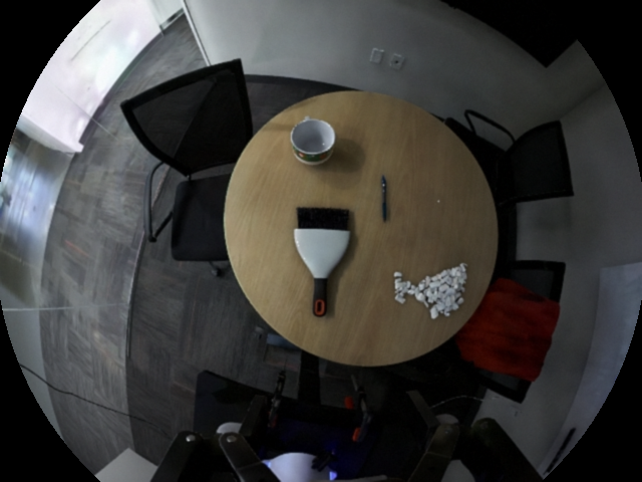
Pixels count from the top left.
[INFO] planar fingertip move to the spot at (277, 402): 0.100 metres to the left, 0.217 metres down
[INFO] L/R of the spot at (360, 395) w.r.t. gripper: right
[INFO] up-down alignment to the spot at (325, 409), tool frame: 0.268 metres down
[INFO] the spot at (360, 395) observed depth: 0.464 metres
